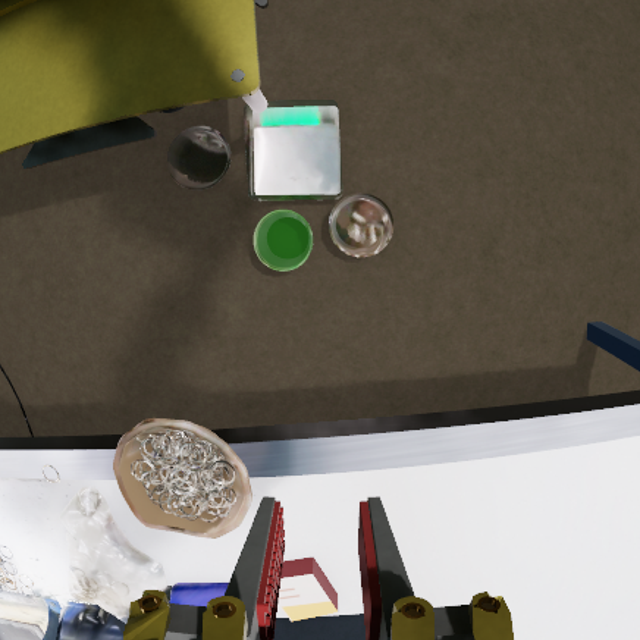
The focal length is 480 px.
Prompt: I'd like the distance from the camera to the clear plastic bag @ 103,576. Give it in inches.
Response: ~15.8in.

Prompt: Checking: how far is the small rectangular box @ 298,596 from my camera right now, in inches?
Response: ~15.0in.

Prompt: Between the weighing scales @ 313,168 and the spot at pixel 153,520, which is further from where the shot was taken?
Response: The weighing scales @ 313,168.

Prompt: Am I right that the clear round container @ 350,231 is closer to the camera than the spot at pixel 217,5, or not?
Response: No.

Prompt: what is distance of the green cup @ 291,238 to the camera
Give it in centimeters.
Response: ~71.2cm.

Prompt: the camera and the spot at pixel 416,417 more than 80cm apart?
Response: No.

